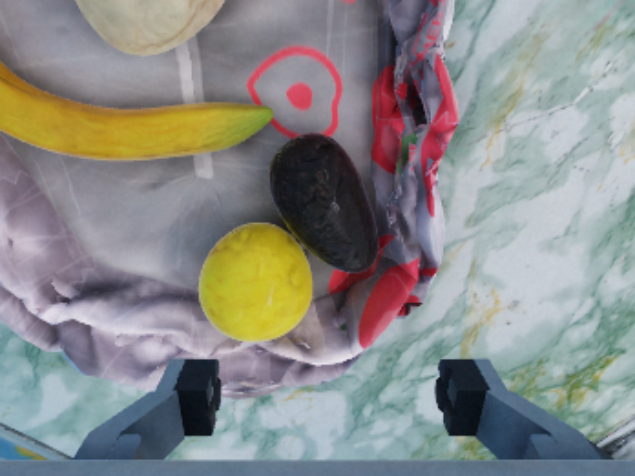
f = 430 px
What's the overall length of the dark avocado at pixel <316, 214>? Report lengths in centimetres.
Answer: My estimate is 8 centimetres.
Quick check: width of the dark avocado at pixel <316, 214>? Report lengths in centimetres.
Answer: About 5 centimetres.
Let me know the depth of the yellow lemon at pixel <236, 298>. Report lengths in centimetres.
Answer: The depth is 24 centimetres.
